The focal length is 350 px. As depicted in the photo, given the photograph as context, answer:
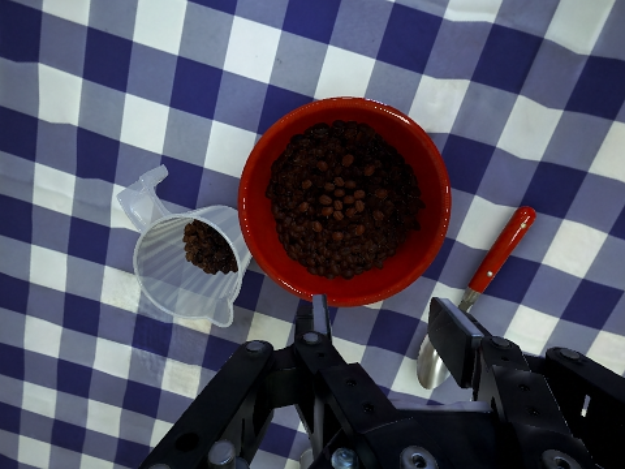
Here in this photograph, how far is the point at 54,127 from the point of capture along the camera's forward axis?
317 mm

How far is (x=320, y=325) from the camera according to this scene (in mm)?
129

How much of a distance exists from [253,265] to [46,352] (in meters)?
0.269

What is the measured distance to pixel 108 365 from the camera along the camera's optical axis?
386mm

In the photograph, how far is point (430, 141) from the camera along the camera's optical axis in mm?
251

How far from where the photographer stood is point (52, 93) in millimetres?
309

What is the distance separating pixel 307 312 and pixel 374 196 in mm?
177

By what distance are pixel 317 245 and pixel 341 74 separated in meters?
0.147

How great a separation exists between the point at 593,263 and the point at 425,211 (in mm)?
173

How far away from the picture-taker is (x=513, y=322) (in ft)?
1.129

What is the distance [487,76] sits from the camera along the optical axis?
28.7 centimetres

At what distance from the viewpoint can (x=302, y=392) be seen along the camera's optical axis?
0.369 feet

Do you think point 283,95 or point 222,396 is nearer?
point 222,396

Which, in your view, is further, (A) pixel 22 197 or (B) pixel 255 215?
(A) pixel 22 197

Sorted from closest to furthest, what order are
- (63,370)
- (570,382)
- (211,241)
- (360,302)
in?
(570,382) → (360,302) → (211,241) → (63,370)

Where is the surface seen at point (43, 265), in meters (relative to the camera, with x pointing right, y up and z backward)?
(-0.284, -0.032, -0.357)

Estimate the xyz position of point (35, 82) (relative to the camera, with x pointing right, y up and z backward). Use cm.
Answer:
(-25.2, 13.8, -30.8)

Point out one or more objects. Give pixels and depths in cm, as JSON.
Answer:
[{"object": "translucent container", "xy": [164, 270], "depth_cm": 29.0}, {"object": "spoon", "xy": [524, 216], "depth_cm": 30.4}, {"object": "red bowl", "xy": [400, 278], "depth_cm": 28.4}]
